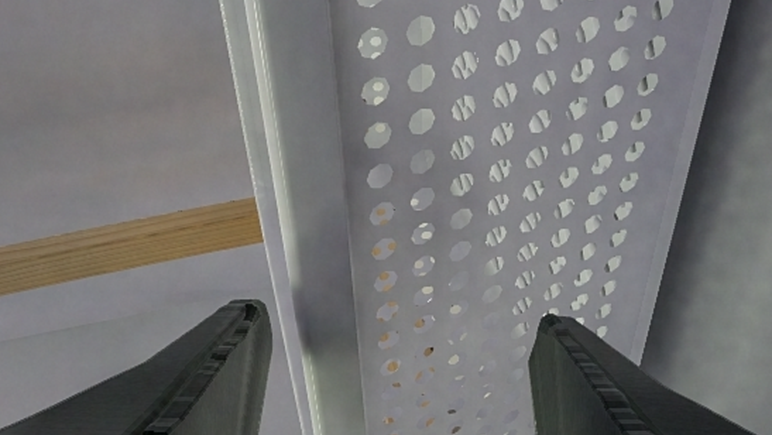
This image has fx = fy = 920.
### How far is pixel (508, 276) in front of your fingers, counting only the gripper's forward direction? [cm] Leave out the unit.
3

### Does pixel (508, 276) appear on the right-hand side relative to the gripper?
yes

